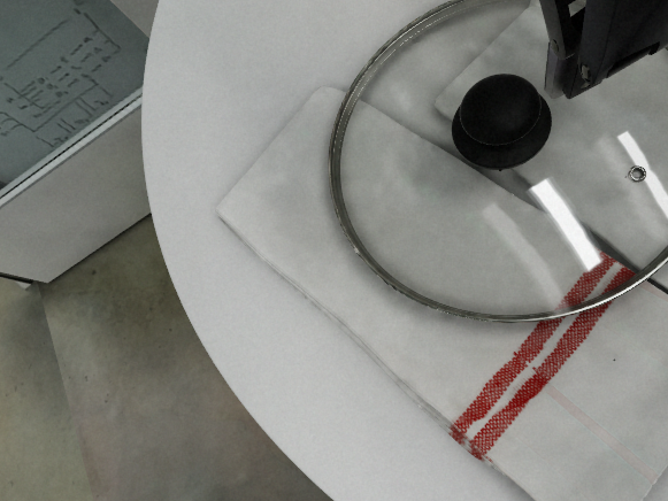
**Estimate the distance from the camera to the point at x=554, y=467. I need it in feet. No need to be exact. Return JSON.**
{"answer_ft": 1}

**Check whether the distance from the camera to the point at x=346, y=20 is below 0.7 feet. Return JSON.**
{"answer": false}

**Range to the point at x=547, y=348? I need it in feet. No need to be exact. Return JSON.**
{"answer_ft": 1}

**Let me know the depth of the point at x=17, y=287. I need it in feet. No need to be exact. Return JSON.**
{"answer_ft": 5}

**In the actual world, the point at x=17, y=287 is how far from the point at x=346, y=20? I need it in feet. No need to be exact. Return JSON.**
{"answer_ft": 5}

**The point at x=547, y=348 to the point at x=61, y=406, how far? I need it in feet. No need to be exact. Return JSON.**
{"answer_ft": 4}

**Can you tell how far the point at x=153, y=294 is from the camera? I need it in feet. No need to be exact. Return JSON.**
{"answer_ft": 4}

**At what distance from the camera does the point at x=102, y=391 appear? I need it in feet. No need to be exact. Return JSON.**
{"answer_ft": 4}

